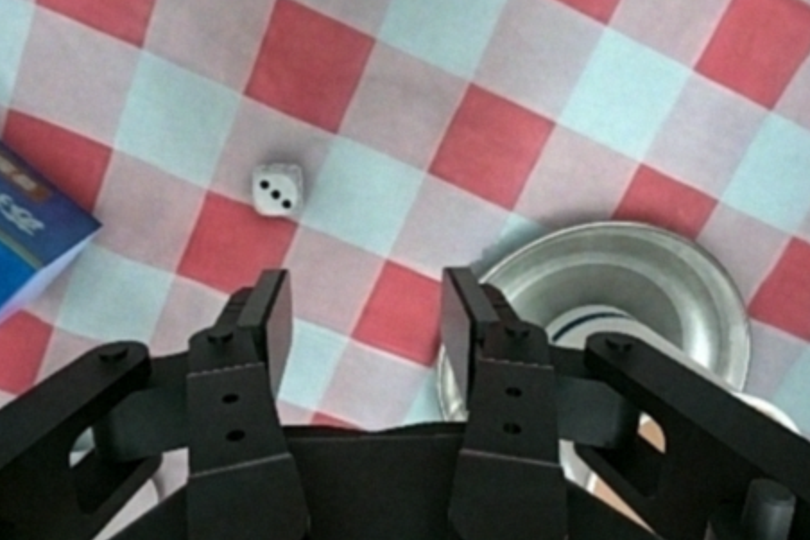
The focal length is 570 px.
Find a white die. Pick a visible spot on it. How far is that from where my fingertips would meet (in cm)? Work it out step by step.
Where the fingertips would meet: pixel (367, 308), depth ≈ 15.4 cm
White die: pixel (285, 182), depth ≈ 21.6 cm
Ahead = object depth - fingertip depth = 21.6 - 15.4 = 6.2 cm
Right of the fingertips ≈ -3.2 cm
Down from the fingertips ≈ -4.0 cm
Total distance = √(ahead² + right² + down²) = √(6.2² + (-3.2)² + (-4.0)²) = 8.0 cm
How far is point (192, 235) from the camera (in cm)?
23.9
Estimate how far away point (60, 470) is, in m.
0.087
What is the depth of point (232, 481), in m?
0.063
